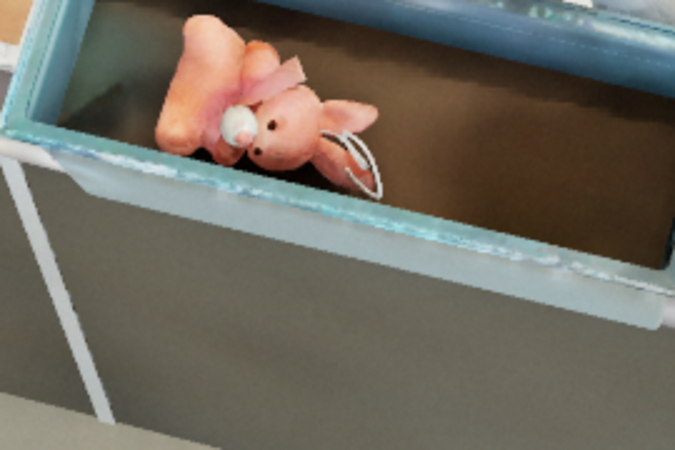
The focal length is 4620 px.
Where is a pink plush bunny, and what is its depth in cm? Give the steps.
Position in the image: (216, 56)
Opposite edges: (172, 81), (372, 124)
Size in the image = √((372 − 172)² + (124 − 81)²) = 205 px
True size ≈ 7.9 cm
Depth = focal length × true size / size in the image = 4620 × 7.9 / 205 = 178.0 cm
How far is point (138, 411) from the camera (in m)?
2.324
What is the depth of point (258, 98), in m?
1.715
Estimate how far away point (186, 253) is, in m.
2.012
